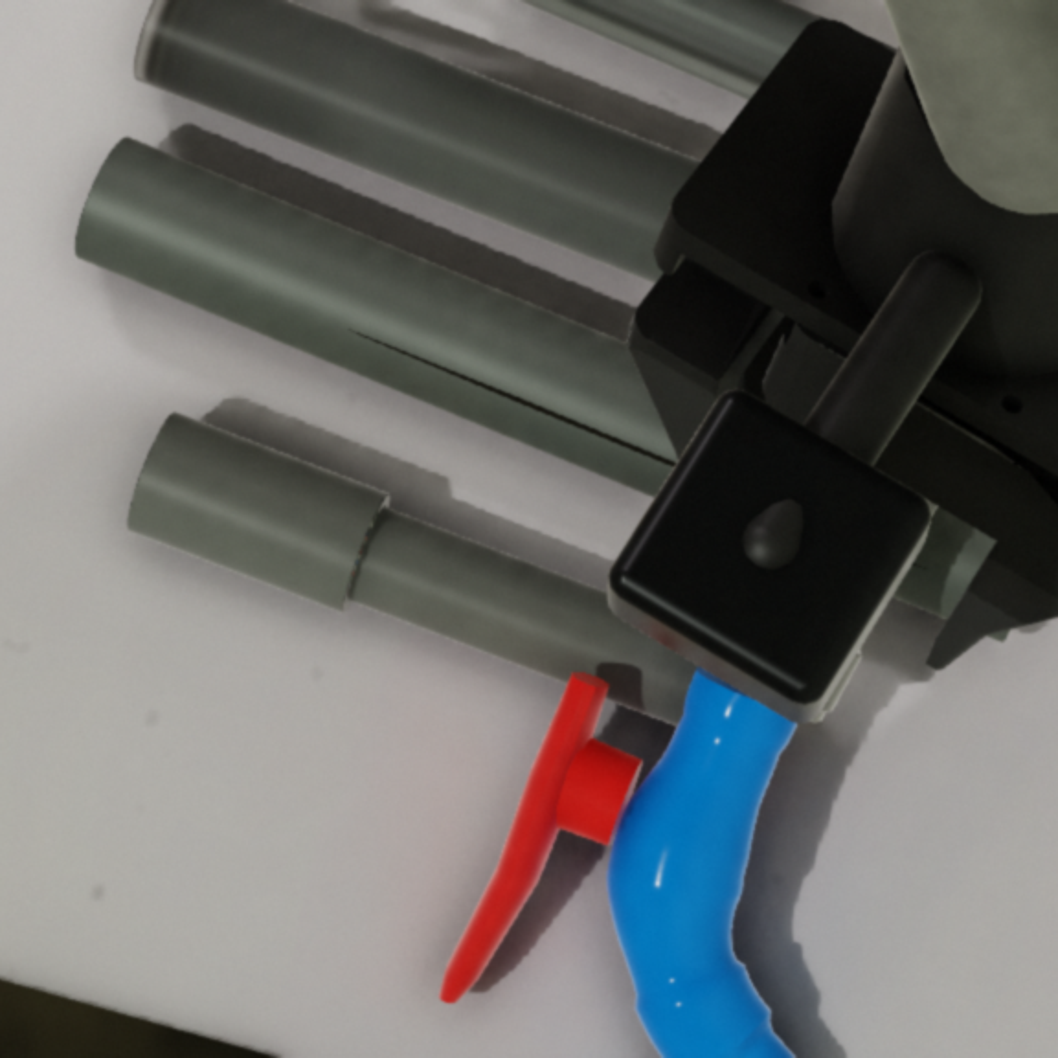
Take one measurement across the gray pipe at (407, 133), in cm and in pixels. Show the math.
Physical size ~ 2.7 cm
Opposite edges: (390, 179), (437, 59)
Size in pixels = sqrt((437 - 390)**2 + (179 - 59)**2) = 129 px
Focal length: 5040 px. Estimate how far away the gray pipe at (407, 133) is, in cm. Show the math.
Distance = focal length * physical size / size in pixels = 5040 * 2.7 / 129 = 105.5 cm
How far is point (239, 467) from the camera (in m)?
1.032
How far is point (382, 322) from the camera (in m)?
1.037
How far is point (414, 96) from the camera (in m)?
1.046
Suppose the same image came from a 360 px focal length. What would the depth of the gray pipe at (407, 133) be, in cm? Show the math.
Distance = focal length * physical size / size in pixels = 360 * 2.7 / 129 = 7.5 cm
